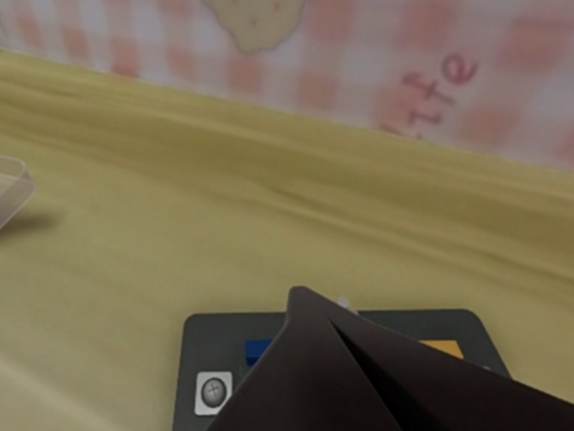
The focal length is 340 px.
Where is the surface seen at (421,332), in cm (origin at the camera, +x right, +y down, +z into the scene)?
(4.1, 3.6, 12.5)

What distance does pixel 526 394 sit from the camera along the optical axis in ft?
0.14

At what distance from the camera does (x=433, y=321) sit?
12.8cm

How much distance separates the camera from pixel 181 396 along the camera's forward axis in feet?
0.34

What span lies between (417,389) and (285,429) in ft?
0.05

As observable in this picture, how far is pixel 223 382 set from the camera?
0.11m

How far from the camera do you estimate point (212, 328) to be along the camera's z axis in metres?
0.12

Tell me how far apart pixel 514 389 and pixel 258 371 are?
0.087ft

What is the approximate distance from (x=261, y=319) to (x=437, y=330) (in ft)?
0.19

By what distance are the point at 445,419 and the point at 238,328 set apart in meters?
0.09

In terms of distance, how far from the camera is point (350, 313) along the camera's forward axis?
7.0 cm

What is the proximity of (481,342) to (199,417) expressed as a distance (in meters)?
0.09

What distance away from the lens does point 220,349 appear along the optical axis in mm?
113

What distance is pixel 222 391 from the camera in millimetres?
103

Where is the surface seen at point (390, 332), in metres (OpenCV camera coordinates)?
(0.015, 0.017, 0.059)

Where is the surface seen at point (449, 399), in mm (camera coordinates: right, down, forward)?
(15, 17, 39)

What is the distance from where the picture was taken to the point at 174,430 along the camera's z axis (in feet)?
0.32

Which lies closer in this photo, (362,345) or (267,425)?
(267,425)
